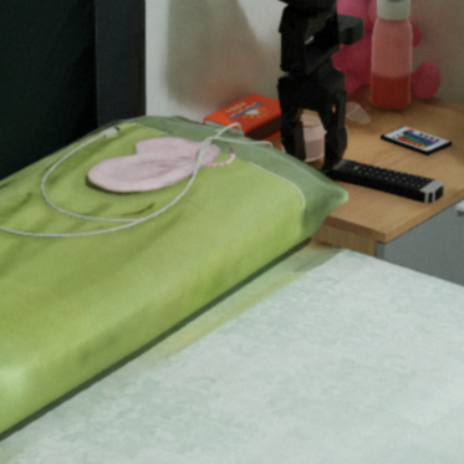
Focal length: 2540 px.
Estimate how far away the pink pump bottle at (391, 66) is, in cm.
411.0
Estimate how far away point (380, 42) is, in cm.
391.8
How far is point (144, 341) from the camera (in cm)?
297.9
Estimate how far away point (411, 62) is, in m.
3.952
